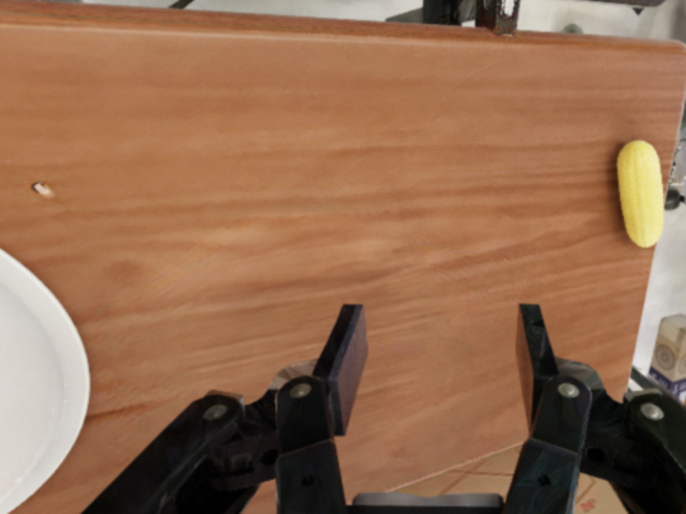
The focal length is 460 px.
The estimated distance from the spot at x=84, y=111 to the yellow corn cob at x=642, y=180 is 32.6 centimeters.
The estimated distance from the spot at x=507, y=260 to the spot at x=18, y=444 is 28.1 centimeters.
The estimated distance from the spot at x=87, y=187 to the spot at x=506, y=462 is 37.1 centimeters.
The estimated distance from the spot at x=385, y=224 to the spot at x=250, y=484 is 18.7 centimeters.
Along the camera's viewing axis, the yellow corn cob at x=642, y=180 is 28.6 centimeters out.
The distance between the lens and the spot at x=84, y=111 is 24.1 centimeters.
